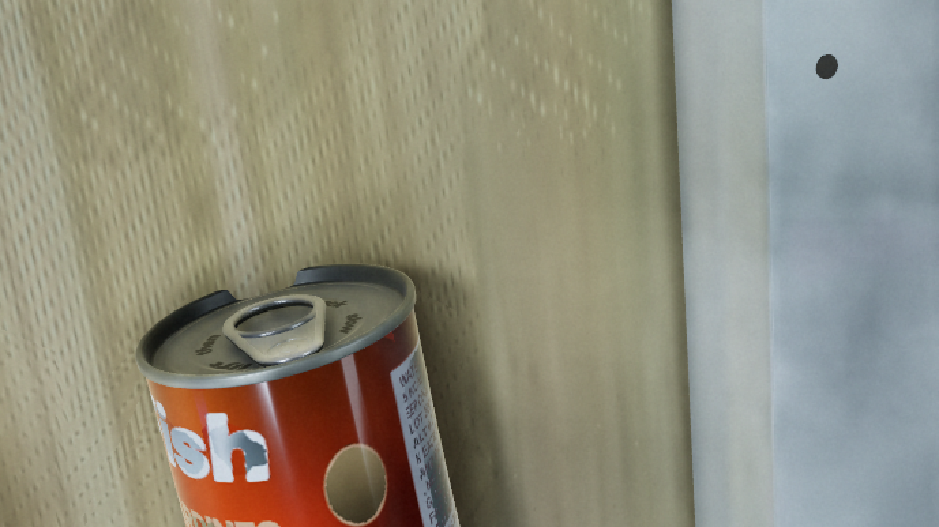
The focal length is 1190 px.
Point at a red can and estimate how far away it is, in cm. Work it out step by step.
Location: (296, 433)
Edges: (170, 471), (436, 418)
Size in pixels = sqrt((436 - 170)**2 + (471 - 418)**2) = 271 px
True size ~ 5.0 cm
Depth = focal length * true size / size in pixels = 1190 * 5.0 / 271 = 22.0 cm
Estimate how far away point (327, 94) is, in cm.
23.9
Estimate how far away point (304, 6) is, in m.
0.234
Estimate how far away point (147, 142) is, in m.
0.233
